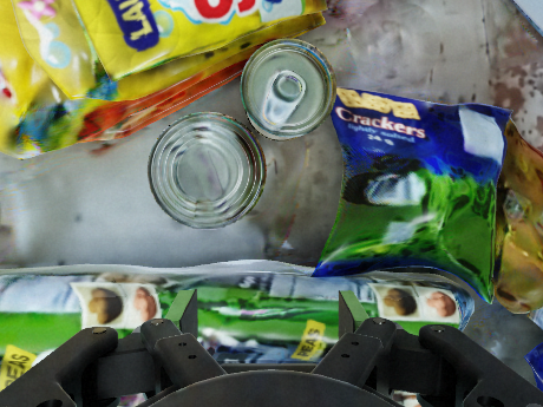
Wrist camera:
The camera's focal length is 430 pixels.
What's the camera's distance to the small can at (286,89)? Answer in cm. Reply in plain English. Answer: Approximately 24.9 centimetres.
What's the distance from my viewpoint to the spot at pixel (315,273)? Answer in cm. Reply in plain English. Answer: 28.6 centimetres or so.
Which is at less depth: the spot at pixel (433,402) or the spot at pixel (19,19)? Reply in plain English. Answer: That would be the spot at pixel (433,402).
How much depth separates the spot at pixel (63,359) from the large can at (211,182)? Answer in cm. Reply in plain English. Answer: by 13.9 centimetres
The spot at pixel (143,404) or the spot at pixel (481,228): which one is nearer the camera? Reply in plain English. Answer: I'd say the spot at pixel (143,404).
Tell me the distance between the camera and the spot at pixel (178,212). Answer in cm. Reply in plain English. Answer: Its depth is about 26.7 centimetres.
